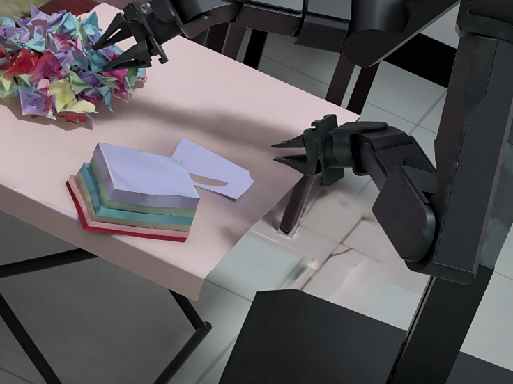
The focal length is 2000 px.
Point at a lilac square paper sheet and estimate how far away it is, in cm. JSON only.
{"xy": [195, 160], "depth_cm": 336.5}
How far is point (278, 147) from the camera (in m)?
3.119
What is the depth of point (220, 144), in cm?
346.4
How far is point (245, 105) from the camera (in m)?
3.644
